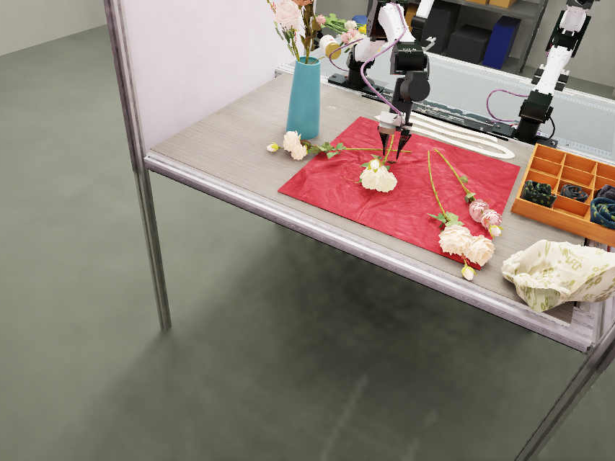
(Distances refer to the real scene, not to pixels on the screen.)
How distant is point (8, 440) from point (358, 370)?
1115mm

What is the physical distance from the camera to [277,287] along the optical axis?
2033 mm

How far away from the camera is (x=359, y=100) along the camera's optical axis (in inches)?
67.30

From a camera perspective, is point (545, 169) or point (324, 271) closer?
point (545, 169)

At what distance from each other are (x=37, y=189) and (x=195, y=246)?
0.901 m

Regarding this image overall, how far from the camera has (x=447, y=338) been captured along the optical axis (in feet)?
6.213

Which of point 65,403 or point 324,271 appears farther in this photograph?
point 324,271

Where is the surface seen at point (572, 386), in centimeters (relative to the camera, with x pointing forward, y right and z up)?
(102.1, 55.6, -32.7)

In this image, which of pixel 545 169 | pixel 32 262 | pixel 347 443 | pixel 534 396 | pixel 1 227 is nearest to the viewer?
pixel 545 169

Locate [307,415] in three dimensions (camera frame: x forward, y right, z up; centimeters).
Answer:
(159.8, 0.0, -60.5)

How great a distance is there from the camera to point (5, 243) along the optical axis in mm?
2104

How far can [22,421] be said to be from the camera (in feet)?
4.962

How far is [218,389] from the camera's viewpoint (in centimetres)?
164.7

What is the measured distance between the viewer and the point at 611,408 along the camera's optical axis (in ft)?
5.598

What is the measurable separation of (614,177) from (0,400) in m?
1.988

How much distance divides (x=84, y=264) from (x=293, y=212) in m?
1.240

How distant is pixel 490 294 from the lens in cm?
103.3
